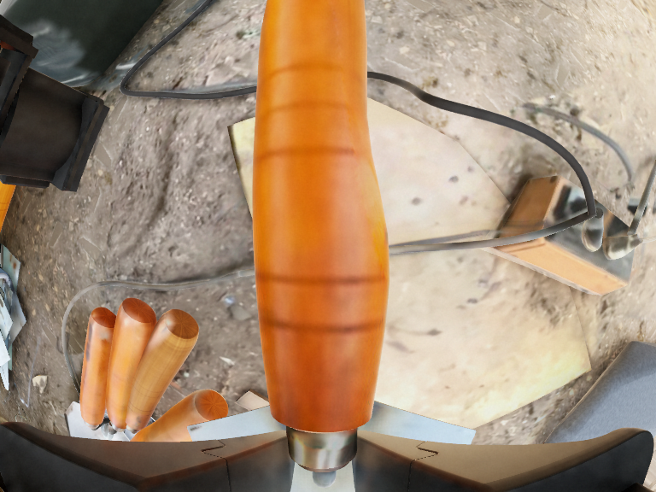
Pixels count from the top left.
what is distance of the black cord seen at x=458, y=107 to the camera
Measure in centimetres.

15.1

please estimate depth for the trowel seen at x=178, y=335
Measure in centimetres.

19.0

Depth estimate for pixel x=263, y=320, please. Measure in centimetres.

6.6

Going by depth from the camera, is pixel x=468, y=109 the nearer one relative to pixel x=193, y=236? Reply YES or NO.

YES

